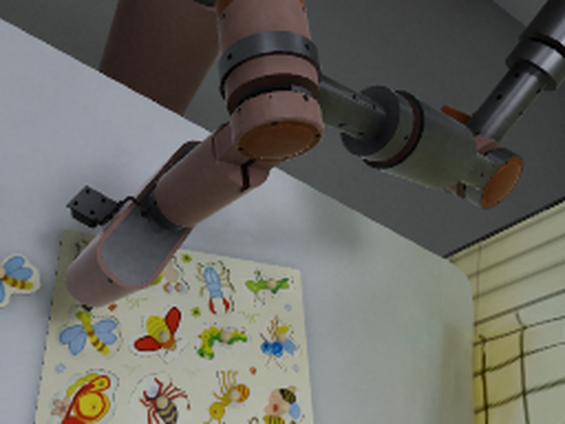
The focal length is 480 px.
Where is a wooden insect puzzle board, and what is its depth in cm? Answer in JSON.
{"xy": [100, 376], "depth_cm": 47.6}
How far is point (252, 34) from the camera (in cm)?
25.7
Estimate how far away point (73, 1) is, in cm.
160.8
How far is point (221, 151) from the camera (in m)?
0.278
